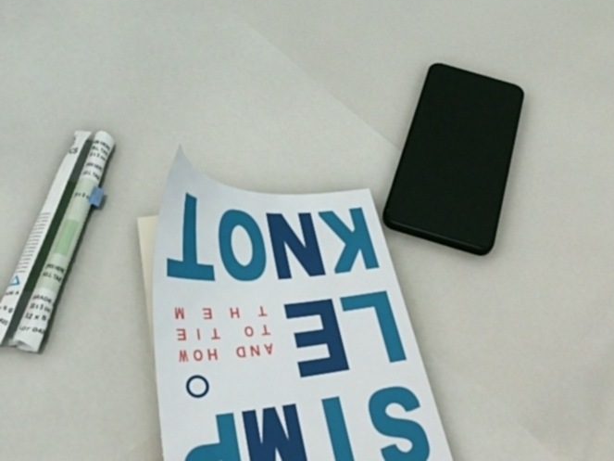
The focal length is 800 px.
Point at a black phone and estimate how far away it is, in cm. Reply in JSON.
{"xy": [442, 181], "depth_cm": 52.0}
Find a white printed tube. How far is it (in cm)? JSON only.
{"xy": [40, 262], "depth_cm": 45.7}
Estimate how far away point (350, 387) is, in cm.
42.2
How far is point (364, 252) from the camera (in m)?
0.472
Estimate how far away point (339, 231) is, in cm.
47.8
